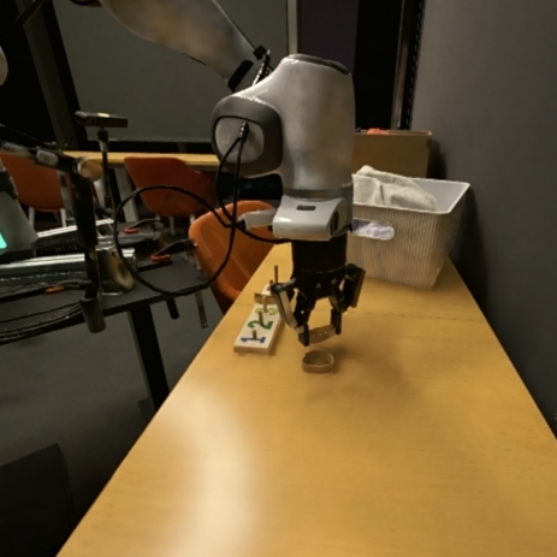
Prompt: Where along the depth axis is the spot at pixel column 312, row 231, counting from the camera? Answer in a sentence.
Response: The spot at pixel column 312, row 231 appears at a camera distance of 37.6 centimetres.

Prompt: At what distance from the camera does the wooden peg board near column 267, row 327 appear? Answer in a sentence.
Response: Relative to the camera, the wooden peg board near column 267, row 327 sits at a depth of 57.3 centimetres.

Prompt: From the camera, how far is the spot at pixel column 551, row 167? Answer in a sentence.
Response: Measured from the camera, the spot at pixel column 551, row 167 is 49.4 centimetres away.

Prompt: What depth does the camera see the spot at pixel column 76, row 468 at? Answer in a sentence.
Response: The camera is separated from the spot at pixel column 76, row 468 by 124.4 centimetres.

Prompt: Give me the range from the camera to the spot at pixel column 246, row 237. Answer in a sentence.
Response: The spot at pixel column 246, row 237 is at a depth of 126.7 centimetres.

